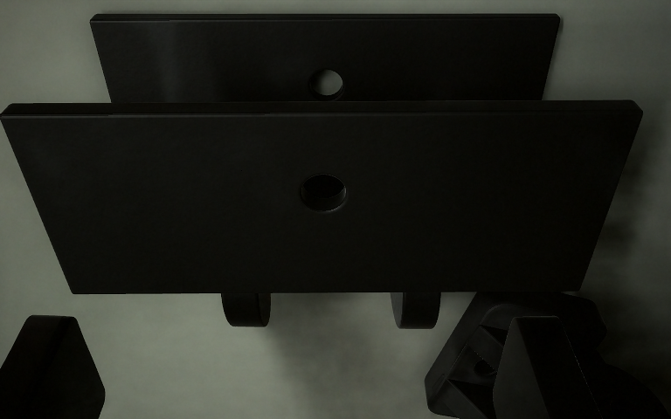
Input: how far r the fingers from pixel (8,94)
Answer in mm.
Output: 66 mm
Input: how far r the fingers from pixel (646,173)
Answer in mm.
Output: 72 mm
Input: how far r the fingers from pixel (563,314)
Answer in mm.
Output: 61 mm
